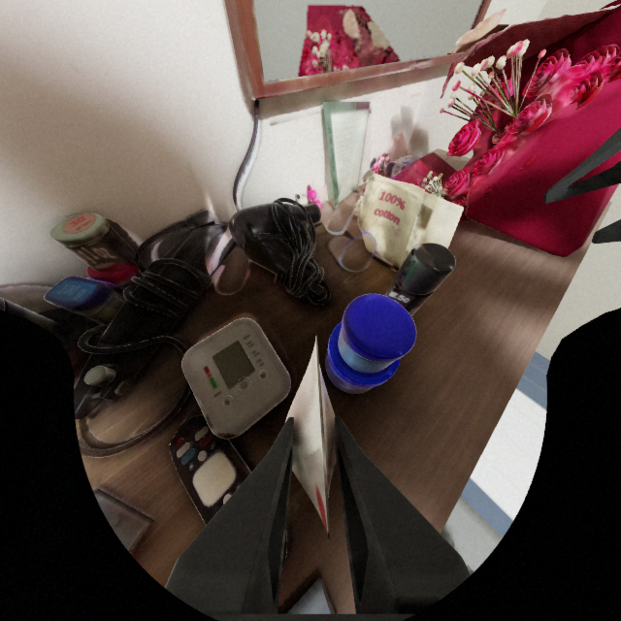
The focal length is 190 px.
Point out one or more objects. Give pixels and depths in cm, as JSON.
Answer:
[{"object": "black hair straightener", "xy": [183, 275], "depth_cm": 28.8}, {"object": "white blood pressure monitor", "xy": [237, 372], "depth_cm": 21.4}, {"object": "black hair dryer", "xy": [260, 234], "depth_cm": 29.7}, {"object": "small jar", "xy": [101, 314], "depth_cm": 23.5}]

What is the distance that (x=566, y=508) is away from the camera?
10mm

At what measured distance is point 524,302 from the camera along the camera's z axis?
314 mm

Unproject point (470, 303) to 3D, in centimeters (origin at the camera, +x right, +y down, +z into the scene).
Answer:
(26.3, -1.2, 31.2)

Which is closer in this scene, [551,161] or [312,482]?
[312,482]

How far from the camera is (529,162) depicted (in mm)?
300

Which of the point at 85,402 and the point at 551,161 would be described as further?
the point at 551,161

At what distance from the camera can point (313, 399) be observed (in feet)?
0.303

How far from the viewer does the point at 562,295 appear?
1.056 feet

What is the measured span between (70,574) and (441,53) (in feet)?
2.446

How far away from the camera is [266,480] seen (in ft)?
0.225

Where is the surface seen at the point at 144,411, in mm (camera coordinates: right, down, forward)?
(-197, 120, 224)

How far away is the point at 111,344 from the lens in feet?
0.746

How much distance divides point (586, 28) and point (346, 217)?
428mm

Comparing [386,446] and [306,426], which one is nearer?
[306,426]

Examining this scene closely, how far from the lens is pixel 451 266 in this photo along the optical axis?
179 mm

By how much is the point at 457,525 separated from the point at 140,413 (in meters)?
0.917

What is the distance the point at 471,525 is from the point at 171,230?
109.6cm
